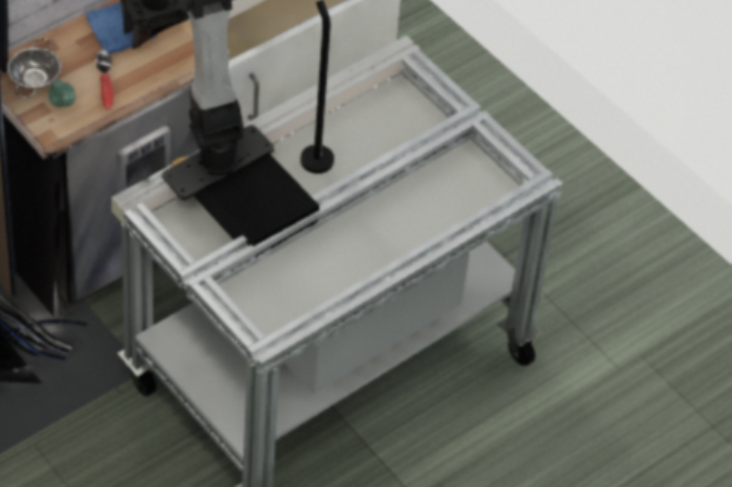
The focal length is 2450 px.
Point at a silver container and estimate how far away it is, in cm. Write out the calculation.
Location: (34, 76)
Opposite edges: (14, 81), (54, 54)
Size in pixels = √((54 - 14)² + (81 - 54)²) = 48 px
Real size ≈ 8.7 cm
Depth = focal length · real size / size in pixels = 2450 · 8.7 / 48 = 444.1 cm
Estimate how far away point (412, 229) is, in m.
4.263
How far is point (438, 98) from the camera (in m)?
4.447
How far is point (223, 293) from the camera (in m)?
4.111
